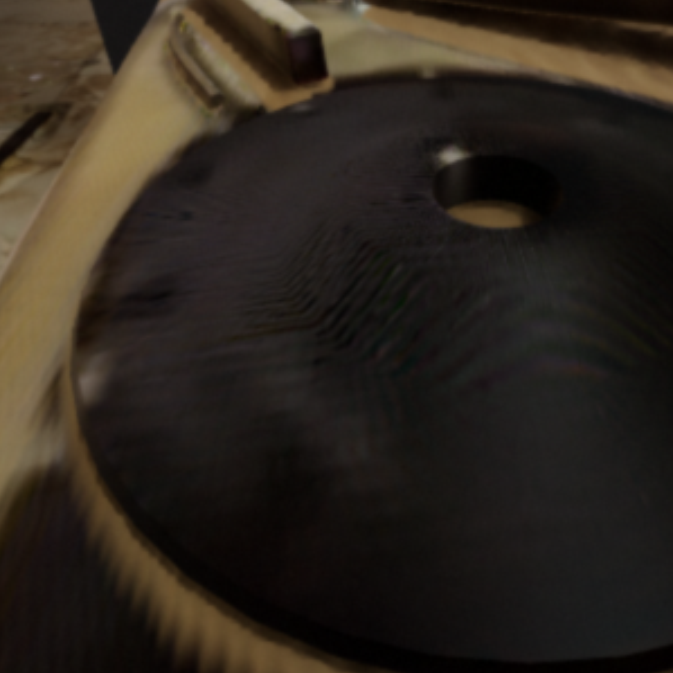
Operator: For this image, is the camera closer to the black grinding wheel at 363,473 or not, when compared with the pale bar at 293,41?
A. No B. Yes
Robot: B
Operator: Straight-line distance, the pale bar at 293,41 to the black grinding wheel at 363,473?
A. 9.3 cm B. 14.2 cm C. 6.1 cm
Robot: A
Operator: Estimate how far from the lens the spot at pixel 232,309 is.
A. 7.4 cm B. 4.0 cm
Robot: A
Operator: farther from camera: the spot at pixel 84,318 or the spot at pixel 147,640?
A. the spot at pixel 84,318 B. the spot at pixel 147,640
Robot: A
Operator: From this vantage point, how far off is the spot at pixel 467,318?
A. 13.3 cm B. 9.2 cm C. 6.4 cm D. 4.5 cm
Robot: C
